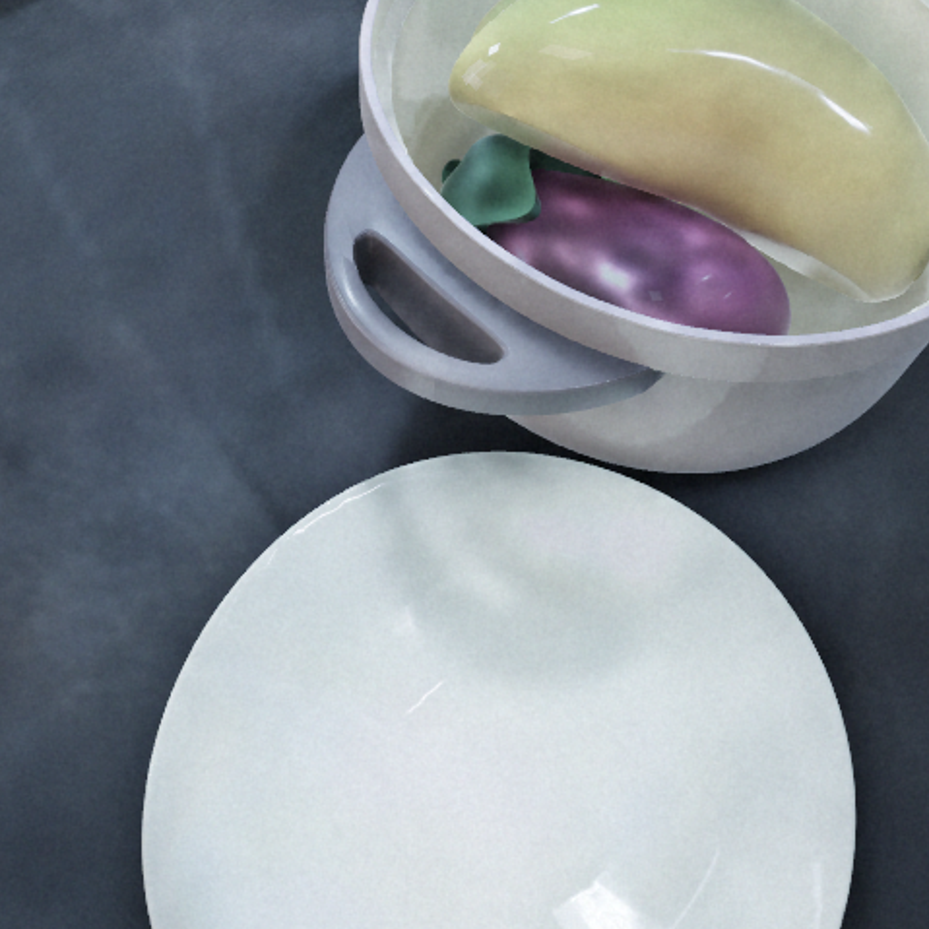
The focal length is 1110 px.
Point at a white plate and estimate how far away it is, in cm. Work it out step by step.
Position in the image: (478, 776)
Edge pixels: (153, 752), (848, 752)
Apparent span = 848 - 153 = 695 px
Real span ≈ 10.1 cm
Depth = focal length * real span / apparent span = 1110 * 10.1 / 695 = 16.1 cm
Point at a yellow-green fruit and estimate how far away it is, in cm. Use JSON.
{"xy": [850, 156], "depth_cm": 18.4}
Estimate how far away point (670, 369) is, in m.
0.161
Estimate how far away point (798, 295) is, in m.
0.229
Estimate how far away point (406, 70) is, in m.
0.204
